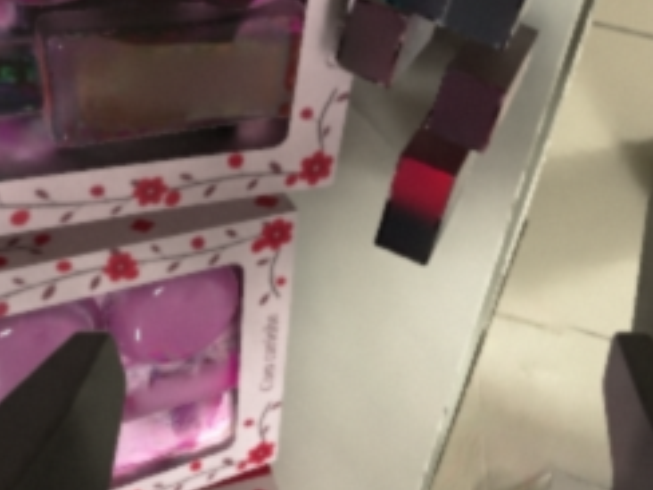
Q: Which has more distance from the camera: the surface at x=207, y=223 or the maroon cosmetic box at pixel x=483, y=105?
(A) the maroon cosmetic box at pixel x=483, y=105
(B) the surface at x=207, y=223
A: (B) the surface at x=207, y=223
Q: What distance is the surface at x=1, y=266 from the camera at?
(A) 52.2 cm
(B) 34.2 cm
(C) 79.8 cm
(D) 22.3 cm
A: (B) 34.2 cm
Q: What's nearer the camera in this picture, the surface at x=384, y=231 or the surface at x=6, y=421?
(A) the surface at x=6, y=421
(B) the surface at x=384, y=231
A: (A) the surface at x=6, y=421
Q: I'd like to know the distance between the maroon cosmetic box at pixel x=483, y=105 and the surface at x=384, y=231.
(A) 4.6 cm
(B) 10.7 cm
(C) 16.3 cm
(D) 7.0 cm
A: (D) 7.0 cm
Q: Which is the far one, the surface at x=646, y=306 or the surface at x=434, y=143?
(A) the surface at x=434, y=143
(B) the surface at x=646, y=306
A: (B) the surface at x=646, y=306
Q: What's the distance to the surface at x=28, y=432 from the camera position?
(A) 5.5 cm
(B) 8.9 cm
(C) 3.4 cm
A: (B) 8.9 cm
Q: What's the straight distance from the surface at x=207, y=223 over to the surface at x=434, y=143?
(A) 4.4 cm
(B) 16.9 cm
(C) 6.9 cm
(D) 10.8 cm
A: (D) 10.8 cm
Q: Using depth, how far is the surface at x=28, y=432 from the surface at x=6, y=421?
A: 0.3 cm
